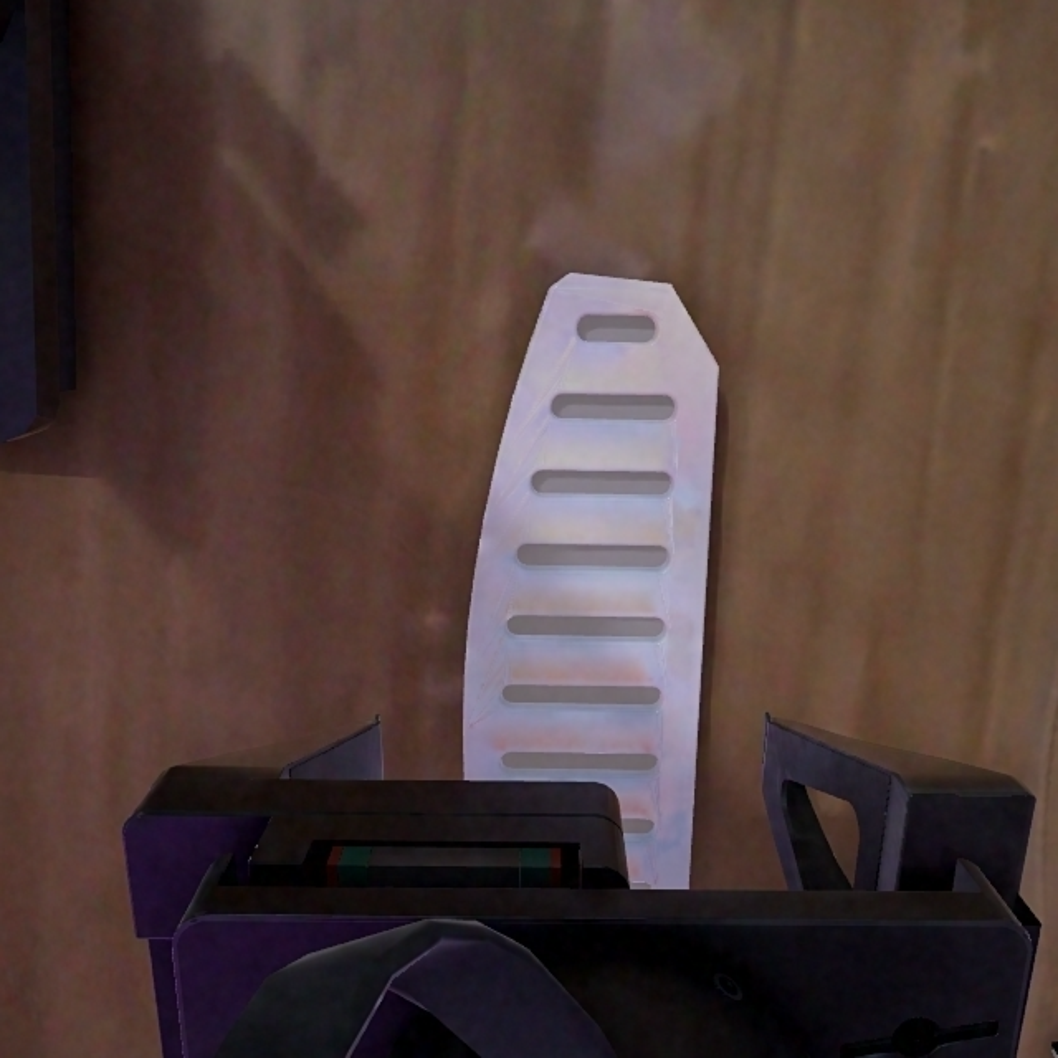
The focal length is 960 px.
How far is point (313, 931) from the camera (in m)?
0.111
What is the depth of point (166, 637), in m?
0.250
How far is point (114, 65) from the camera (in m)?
0.221
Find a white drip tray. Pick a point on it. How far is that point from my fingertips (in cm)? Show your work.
Where the fingertips would meet: pixel (570, 744), depth: about 21.6 cm
White drip tray: pixel (610, 670), depth: about 22.6 cm
Ahead = object depth - fingertip depth = 22.6 - 21.6 = 1.0 cm
Right of the fingertips: about 1.0 cm
Down from the fingertips: about -1.5 cm
Distance = sqrt(ahead^2 + right^2 + down^2) = sqrt(1.0^2 + 1.0^2 + (-1.5)^2) = 2.1 cm
